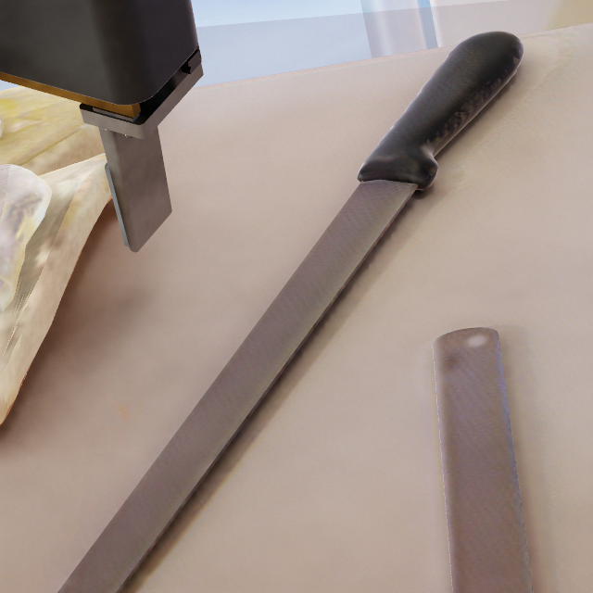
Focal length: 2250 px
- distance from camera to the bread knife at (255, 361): 75.5 cm.
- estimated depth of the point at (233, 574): 66.4 cm.
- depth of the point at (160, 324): 80.2 cm.
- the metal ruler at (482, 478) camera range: 67.7 cm.
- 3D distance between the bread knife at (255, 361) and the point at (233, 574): 10.9 cm.
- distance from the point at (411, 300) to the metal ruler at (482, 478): 11.8 cm.
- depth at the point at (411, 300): 78.1 cm.
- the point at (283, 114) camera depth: 93.4 cm.
